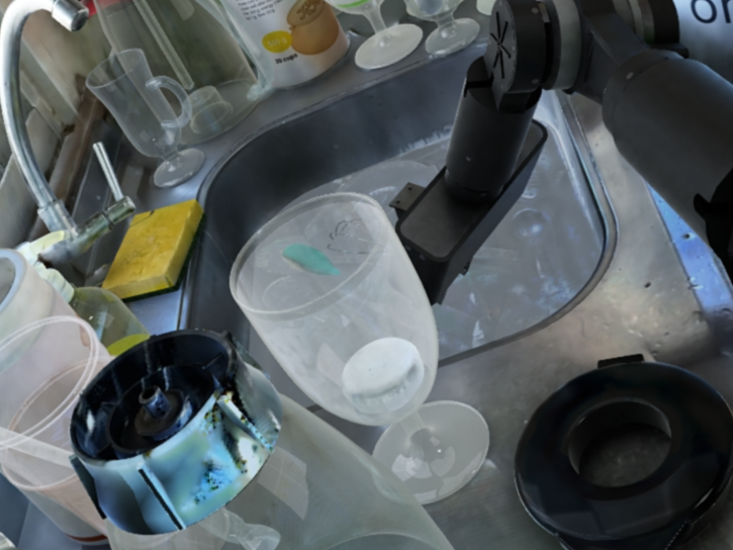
[request] camera to the clear glass located at x=351, y=351 distance pls
Measure in cm.
[reply] 53.1 cm
[request] For this image, determine the depth of the empty glass mug located at x=130, y=67. Measure in cm.
[reply] 103.7 cm
[request] Distance from camera to the stemmed glass located at x=435, y=8: does it exceed 50 cm?
[reply] yes
[request] Please tell me the depth of the black blender lid located at x=631, y=544 as seen from the camera. Measure in cm.
[reply] 51.3 cm
[request] What is the depth value of point x=328, y=53? Measure in cm.
[reply] 108.9 cm
[request] How far is the stemmed glass located at x=435, y=8 away from the black blender lid located at x=631, y=544? Measure in cm.
[reply] 62.2 cm
[request] How far does the camera sit from point x=133, y=281? Measure in cm.
[reply] 91.5 cm
